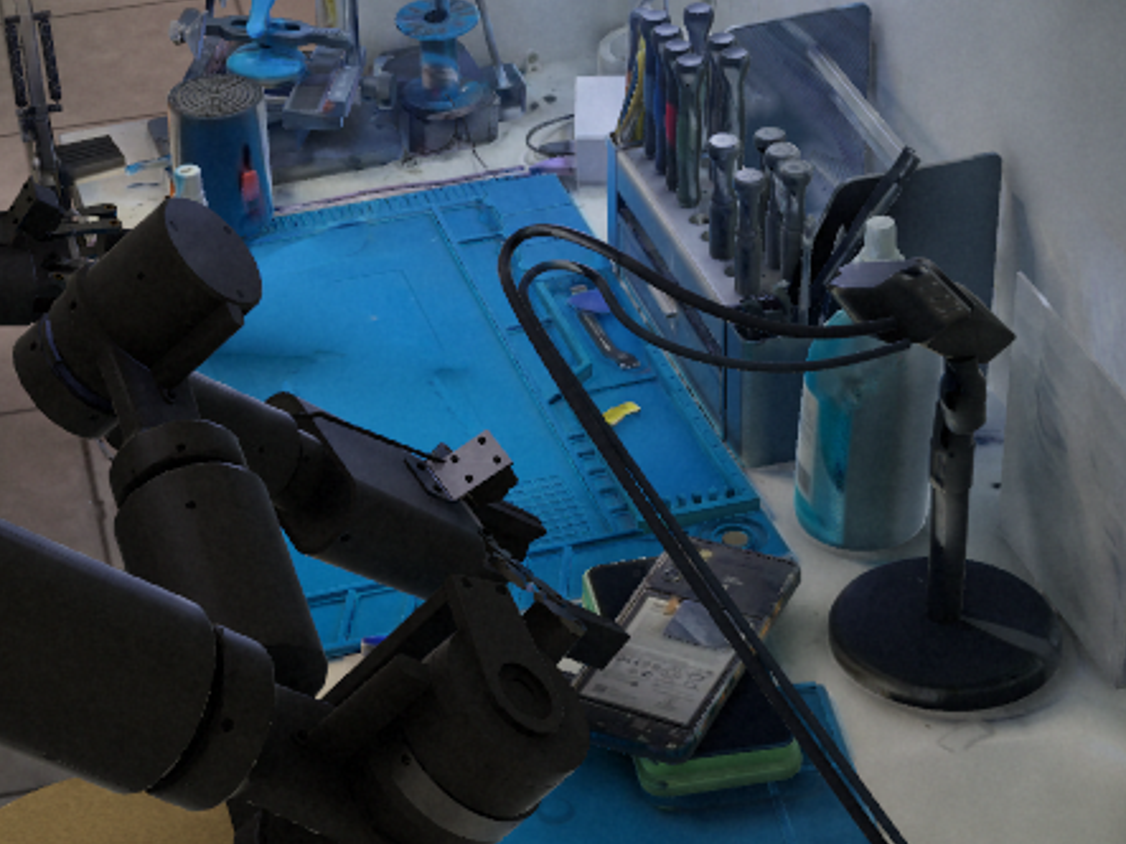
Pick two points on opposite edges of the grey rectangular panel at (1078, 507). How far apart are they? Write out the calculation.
True span ≈ 19.8 cm
Edge pixels: (1041, 294), (1107, 675)
Span in the image = √((1107 − 1041)² + (675 − 294)²) = 387 px
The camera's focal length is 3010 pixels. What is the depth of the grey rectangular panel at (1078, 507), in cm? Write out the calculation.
Distance = focal length × true span / span in the image = 3010 × 19.8 / 387 = 154.0 cm
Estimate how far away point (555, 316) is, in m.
1.852
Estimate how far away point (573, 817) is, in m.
1.486
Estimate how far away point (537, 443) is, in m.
1.756
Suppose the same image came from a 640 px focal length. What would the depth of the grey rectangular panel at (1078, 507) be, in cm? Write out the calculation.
Distance = focal length × true span / span in the image = 640 × 19.8 / 387 = 32.7 cm
